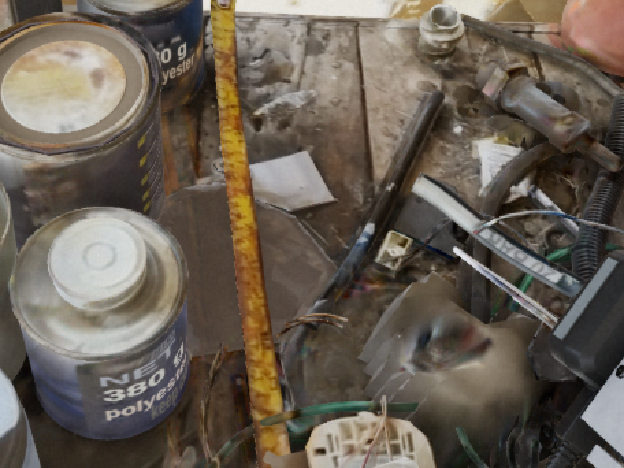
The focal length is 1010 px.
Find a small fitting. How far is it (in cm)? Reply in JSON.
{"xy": [438, 28], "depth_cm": 72.5}
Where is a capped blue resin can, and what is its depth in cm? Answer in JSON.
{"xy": [77, 366], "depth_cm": 47.3}
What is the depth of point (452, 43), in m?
0.726
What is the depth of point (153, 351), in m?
0.482
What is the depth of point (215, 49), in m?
0.719
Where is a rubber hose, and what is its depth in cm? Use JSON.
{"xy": [491, 203], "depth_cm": 64.7}
